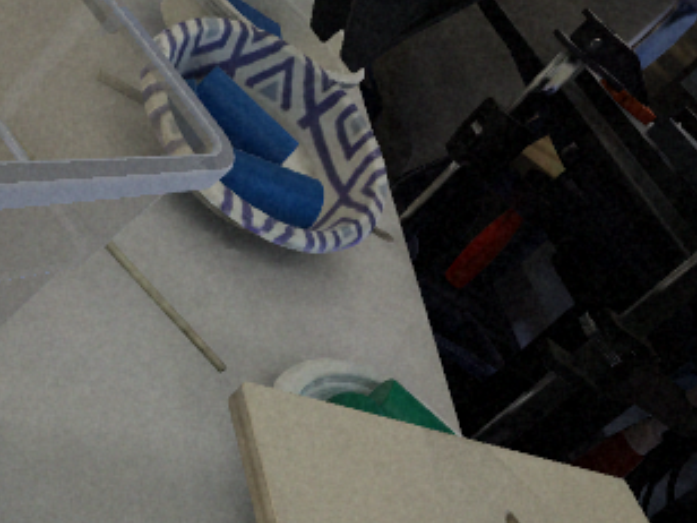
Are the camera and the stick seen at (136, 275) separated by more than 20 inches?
no
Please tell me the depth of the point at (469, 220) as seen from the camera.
It's 47.8 inches away.
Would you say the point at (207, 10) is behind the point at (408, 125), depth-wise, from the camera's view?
no
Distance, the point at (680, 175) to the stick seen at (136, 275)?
My estimate is 13.7 inches.
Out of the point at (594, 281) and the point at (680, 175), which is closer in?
The point at (680, 175) is nearer the lens.
